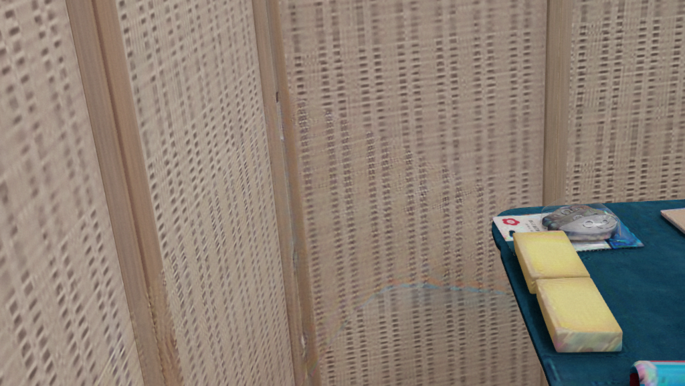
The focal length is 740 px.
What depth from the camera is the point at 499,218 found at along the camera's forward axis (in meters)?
1.08

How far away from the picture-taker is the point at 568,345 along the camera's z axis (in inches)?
30.69

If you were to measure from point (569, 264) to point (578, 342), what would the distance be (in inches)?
5.73

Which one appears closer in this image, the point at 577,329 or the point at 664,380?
the point at 664,380

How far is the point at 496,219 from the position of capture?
3.556ft

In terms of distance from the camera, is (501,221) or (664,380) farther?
(501,221)

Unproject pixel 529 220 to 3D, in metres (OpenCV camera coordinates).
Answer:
(0.271, 0.040, 1.073)

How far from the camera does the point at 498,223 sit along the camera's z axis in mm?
1071

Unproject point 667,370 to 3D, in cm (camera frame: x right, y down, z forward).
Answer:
(29.8, 16.2, 67.8)

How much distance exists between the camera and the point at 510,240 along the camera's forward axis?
1022mm

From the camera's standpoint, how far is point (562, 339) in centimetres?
77.7

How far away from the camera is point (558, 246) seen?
37.07 inches

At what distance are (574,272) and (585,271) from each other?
0.01 meters

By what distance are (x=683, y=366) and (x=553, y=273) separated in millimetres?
221

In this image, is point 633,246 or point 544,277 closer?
point 544,277

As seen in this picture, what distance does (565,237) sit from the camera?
963mm

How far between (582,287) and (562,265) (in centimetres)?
5.4
